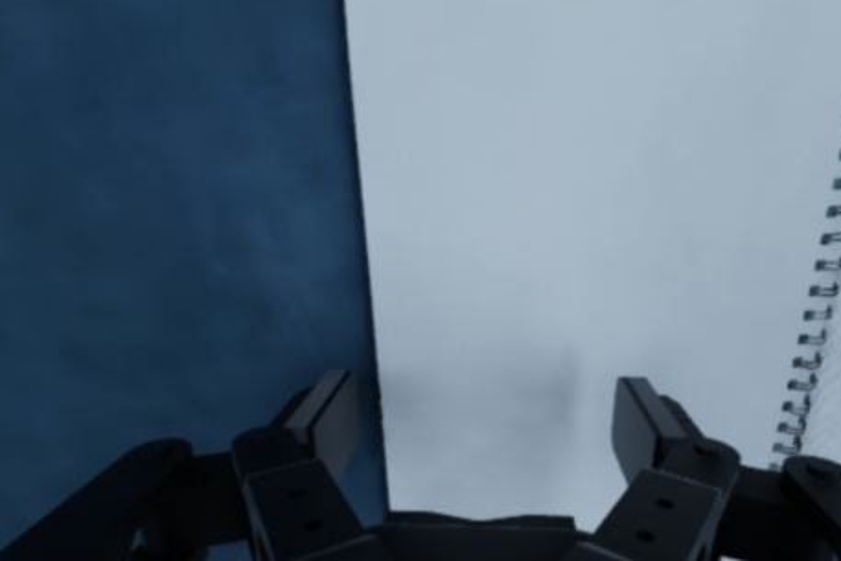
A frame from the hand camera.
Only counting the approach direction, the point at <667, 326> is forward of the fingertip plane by 2.6 cm.
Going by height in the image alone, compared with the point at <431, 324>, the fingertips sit lower.
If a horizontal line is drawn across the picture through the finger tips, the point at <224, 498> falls below it.
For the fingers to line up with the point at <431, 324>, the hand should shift 1.5 cm to the left.
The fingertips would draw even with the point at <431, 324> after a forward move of 0.7 cm.
